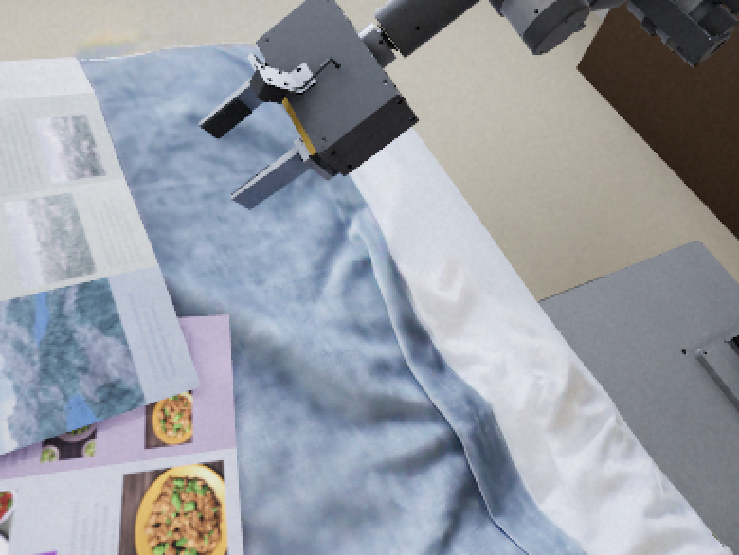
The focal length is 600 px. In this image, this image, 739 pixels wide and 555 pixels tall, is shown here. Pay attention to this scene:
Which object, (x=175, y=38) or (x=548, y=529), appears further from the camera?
(x=175, y=38)

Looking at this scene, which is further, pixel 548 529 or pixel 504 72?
pixel 504 72

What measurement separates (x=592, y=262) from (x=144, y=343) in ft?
3.98

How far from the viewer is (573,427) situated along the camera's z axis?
22.33 inches

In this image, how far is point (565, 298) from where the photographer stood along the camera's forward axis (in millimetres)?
960

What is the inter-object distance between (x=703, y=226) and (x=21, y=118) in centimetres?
169.1

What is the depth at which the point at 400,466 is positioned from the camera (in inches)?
20.80

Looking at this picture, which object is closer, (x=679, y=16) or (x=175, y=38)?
(x=679, y=16)

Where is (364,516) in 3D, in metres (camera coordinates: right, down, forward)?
(-0.001, 0.195, 0.503)

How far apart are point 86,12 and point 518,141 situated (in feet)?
3.91

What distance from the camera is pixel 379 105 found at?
0.47 metres

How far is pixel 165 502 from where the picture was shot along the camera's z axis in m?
0.47

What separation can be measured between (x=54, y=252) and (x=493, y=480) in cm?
44.3

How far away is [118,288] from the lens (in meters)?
0.56

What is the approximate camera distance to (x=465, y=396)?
564mm

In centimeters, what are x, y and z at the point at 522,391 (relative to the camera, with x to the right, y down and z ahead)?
(15.4, 11.3, 58.3)

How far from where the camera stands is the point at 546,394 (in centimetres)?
57.9

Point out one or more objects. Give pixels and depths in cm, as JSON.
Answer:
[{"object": "white bedding", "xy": [455, 290], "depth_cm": 64.2}]
